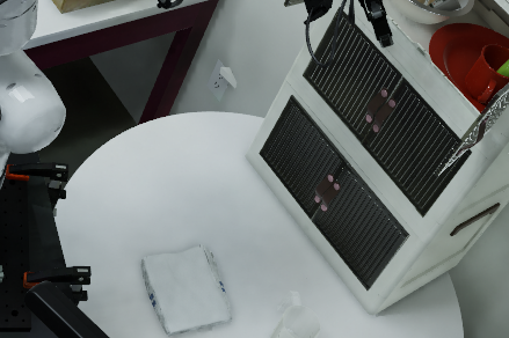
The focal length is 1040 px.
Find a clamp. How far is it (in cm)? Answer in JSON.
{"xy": [19, 171], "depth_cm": 182.0}
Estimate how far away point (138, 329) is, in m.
1.975
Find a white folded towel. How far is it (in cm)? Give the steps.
Position in the image: (182, 277)
Opposite edges: (150, 299), (221, 279)
Size in pixels = √((221 - 150)² + (299 - 279)²) = 74 px
Real size ≈ 15.4 cm
Distance from the camera = focal length · real size / size in pixels = 1040 · 15.4 / 74 = 216.4 cm
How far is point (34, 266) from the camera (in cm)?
173.4
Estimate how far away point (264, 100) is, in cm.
282.2
